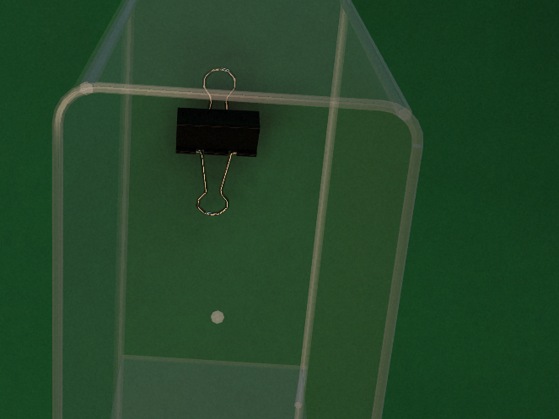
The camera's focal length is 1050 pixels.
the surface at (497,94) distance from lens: 20 centimeters
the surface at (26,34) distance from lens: 19 centimeters
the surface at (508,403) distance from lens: 23 centimeters
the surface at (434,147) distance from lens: 20 centimeters
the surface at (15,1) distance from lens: 19 centimeters
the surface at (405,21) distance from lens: 19 centimeters
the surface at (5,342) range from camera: 22 centimeters
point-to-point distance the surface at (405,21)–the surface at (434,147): 3 centimeters
